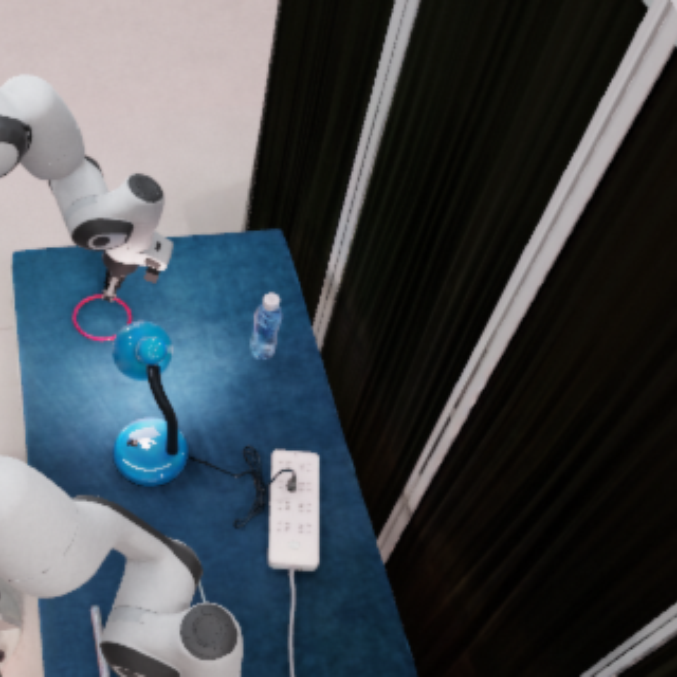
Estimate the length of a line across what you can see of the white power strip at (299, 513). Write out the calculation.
True span ≈ 9.2 cm
Edges: (268, 513), (318, 513)
Span in the image = 318 − 268 = 50 px
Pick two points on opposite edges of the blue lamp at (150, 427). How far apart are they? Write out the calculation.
True span ≈ 30.4 cm
Edges: (150, 322), (150, 486)
Span in the image = 486 − 322 = 164 px
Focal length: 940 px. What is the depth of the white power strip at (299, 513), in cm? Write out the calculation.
Depth = focal length × true span / span in the image = 940 × 9.2 / 50 = 173.0 cm
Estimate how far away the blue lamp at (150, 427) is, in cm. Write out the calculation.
Depth = focal length × true span / span in the image = 940 × 30.4 / 164 = 174.2 cm
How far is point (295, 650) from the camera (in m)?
1.593
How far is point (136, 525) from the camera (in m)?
1.157
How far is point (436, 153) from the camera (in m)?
1.657
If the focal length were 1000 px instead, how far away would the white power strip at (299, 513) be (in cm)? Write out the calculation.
Depth = focal length × true span / span in the image = 1000 × 9.2 / 50 = 184.0 cm
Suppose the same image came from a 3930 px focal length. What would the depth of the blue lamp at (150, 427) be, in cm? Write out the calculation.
Depth = focal length × true span / span in the image = 3930 × 30.4 / 164 = 728.5 cm
